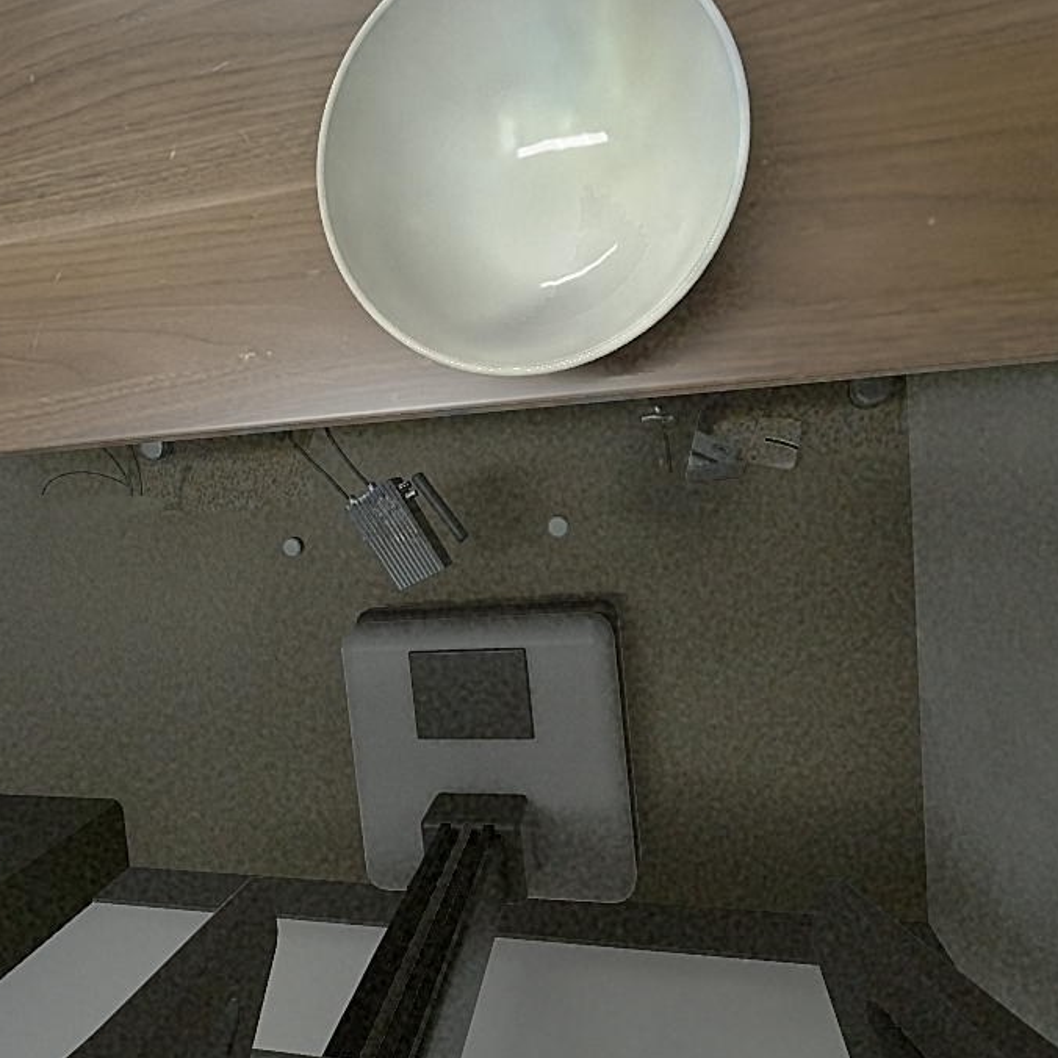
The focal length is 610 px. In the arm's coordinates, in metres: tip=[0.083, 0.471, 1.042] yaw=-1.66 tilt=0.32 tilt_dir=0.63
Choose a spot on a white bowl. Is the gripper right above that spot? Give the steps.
White bowl: pixel (590, 136)
Where the gripper would land: (625, 489)
Offset right in the picture ≈ -0.005 m
Offset up in the picture ≈ 0.199 m
Picture right, in the arm's axes = (cos(yaw), sin(yaw)) = (cos(-1.66), sin(-1.66)) = (-0.089, -0.996)
Picture up, in the arm's axes = (-sin(yaw), cos(yaw)) = (0.996, -0.089)
Move = offset right · picture right + offset up · picture up = -0.005 · (-0.089, -0.996) + 0.199 · (0.996, -0.089) = (0.199, -0.013) m
New position = tip + move = (0.083, 0.471) + (0.199, -0.013) = (0.282, 0.458) m
Length of the move = √(0.199² + (-0.013)²) = 0.199 m
Lined up (within 0.02 m)? 0.199 ≥ 0.02, so no
